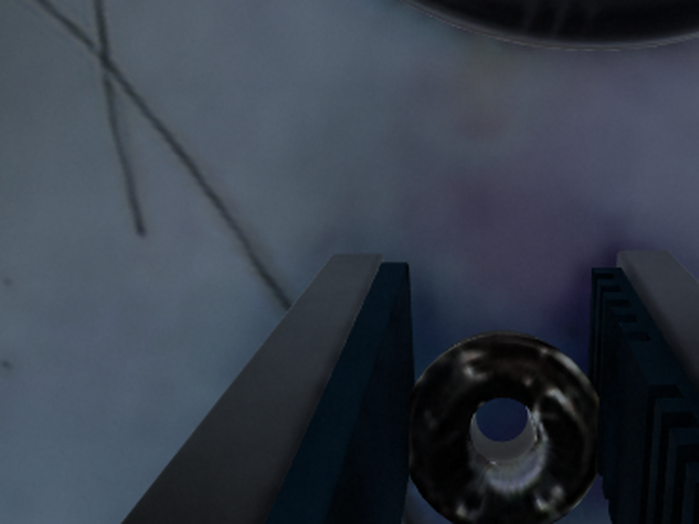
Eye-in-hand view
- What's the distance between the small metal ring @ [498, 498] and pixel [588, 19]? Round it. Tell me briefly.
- Just about 0.05 meters.
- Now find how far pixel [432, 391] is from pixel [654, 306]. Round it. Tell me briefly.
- Roughly 0.03 meters in a straight line.
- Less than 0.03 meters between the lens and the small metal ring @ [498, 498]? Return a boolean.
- false
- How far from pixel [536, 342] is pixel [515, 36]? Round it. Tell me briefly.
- Around 0.03 meters, point to point.
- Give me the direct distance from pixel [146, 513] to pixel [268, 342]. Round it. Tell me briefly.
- Approximately 0.02 meters.
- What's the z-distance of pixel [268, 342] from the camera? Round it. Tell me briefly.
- 0.06 meters from the camera.
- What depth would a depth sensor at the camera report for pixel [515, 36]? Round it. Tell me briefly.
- 0.08 meters.
